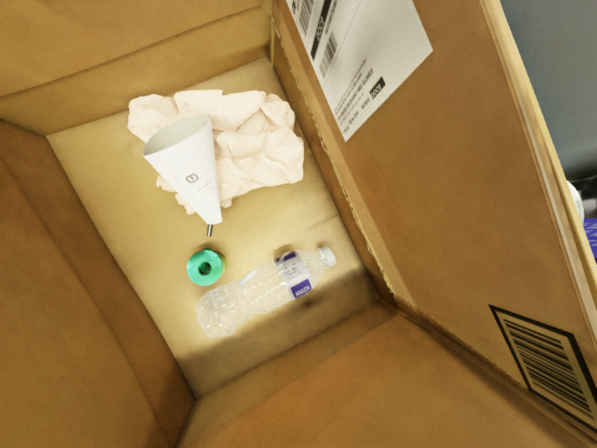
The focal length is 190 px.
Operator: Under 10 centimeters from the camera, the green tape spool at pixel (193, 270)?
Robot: No.
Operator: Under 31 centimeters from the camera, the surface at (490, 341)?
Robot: Yes.
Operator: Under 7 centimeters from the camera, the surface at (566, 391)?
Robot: No.
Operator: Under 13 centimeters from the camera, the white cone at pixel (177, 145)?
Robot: No.
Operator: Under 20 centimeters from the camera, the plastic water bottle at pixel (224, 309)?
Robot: No.
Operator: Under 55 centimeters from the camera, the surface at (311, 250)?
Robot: Yes.
